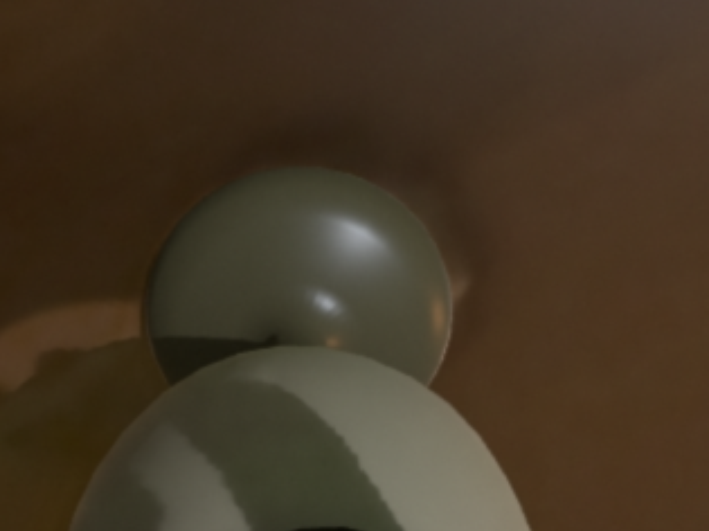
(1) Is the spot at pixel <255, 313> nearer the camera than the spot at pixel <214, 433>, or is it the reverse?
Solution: The spot at pixel <214, 433>.
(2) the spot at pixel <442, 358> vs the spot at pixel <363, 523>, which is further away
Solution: The spot at pixel <442, 358>.
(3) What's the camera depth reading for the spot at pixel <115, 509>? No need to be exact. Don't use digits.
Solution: Sixteen centimetres.
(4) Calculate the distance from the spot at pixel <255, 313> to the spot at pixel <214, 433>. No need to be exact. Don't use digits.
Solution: Ten centimetres.
